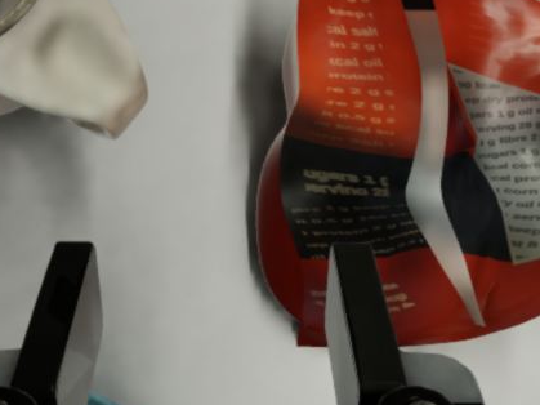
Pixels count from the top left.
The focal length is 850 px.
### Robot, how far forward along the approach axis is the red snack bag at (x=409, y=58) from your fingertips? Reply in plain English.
Close to 4.5 in.

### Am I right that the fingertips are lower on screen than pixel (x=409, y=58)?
Yes.

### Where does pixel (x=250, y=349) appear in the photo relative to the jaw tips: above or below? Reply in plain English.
In the photo, pixel (x=250, y=349) is below the jaw tips.

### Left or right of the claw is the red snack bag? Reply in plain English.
right

